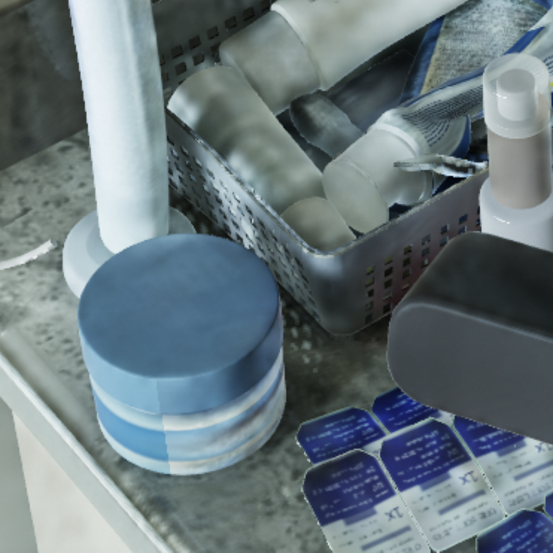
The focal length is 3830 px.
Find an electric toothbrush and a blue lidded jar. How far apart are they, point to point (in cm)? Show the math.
Electric toothbrush: at (114, 85), depth: about 135.1 cm
Blue lidded jar: at (137, 440), depth: about 133.9 cm
Difference across the image: about 12.4 cm
Depth difference = 135.1 - 133.9 = 1.2 cm
Total distance = sqrt(difference across the image^2 + depth difference^2) = sqrt(12.4^2 + 1.2^2) = 12.5 cm
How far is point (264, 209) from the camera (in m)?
1.360
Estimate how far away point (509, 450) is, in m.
1.331
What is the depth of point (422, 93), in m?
1.457
